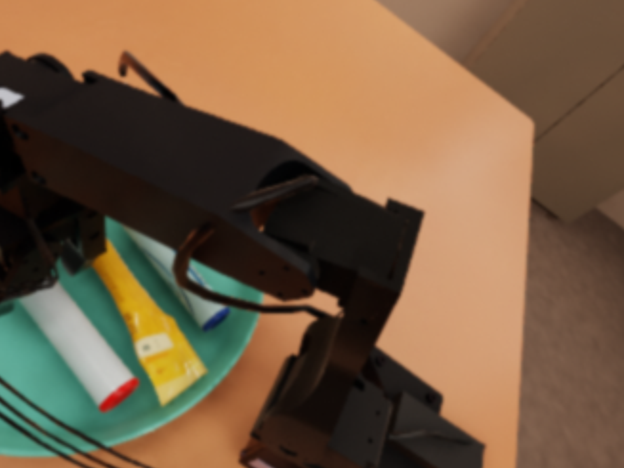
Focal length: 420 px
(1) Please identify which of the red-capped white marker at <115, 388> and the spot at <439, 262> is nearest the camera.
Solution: The red-capped white marker at <115, 388> is nearer the lens.
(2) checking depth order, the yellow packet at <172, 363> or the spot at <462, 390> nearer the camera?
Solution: That's the yellow packet at <172, 363>.
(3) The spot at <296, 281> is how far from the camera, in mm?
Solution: The depth is 104mm.
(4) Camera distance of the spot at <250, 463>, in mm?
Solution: Roughly 238mm.
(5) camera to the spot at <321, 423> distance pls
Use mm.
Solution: Somewhere near 151mm.
